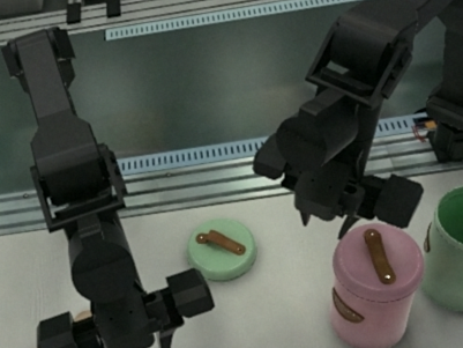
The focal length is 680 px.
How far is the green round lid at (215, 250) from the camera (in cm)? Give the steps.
Real size ≈ 11.1 cm
Edges: (186, 250), (257, 250)
Size in the image = 257 − 186 = 71 px
Depth = focal length × real size ÷ size in the image = 680 × 11.1 ÷ 71 = 106.3 cm
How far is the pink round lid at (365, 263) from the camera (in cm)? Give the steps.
Real size ≈ 10.9 cm
Edges: (332, 263), (423, 263)
Size in the image = 423 − 332 = 91 px
Depth = focal length × real size ÷ size in the image = 680 × 10.9 ÷ 91 = 81.5 cm
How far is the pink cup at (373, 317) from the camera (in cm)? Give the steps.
Real size ≈ 10.2 cm
Edges: (330, 308), (406, 325)
Size in the image = √((406 − 330)² + (325 − 308)²) = 78 px
Depth = focal length × real size ÷ size in the image = 680 × 10.2 ÷ 78 = 88.9 cm
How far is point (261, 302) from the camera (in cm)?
101.8
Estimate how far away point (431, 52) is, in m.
1.293
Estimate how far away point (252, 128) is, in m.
1.236
